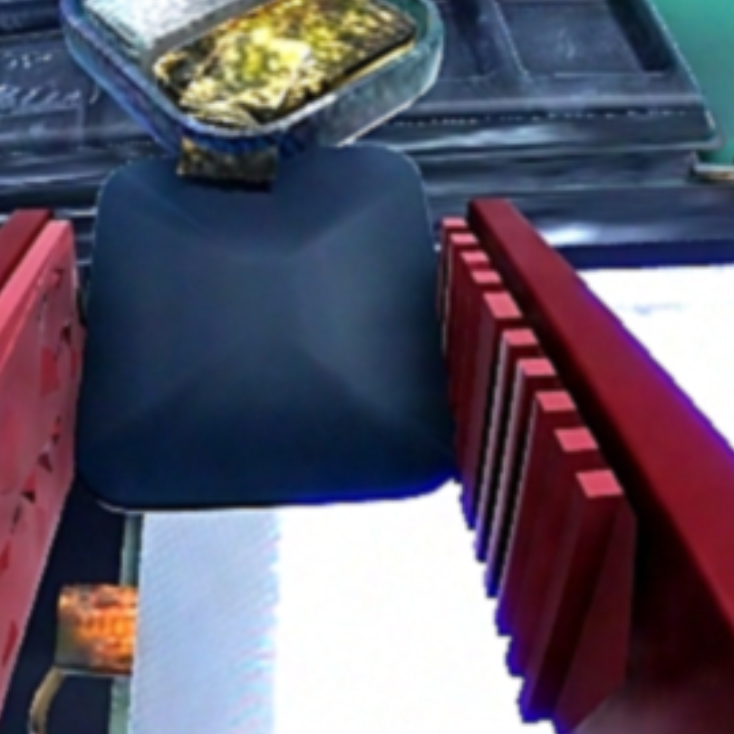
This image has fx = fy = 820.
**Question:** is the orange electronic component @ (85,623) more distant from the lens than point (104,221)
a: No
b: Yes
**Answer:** b

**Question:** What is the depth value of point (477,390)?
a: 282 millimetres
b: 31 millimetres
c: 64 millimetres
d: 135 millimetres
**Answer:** c

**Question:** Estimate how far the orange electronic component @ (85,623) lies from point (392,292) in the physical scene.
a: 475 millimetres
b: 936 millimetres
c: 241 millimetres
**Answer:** c

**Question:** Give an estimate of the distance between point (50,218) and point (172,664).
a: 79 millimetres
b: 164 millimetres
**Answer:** b

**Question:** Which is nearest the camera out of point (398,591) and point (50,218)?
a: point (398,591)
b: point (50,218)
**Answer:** b

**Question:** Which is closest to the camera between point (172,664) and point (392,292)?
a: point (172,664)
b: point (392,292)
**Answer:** b

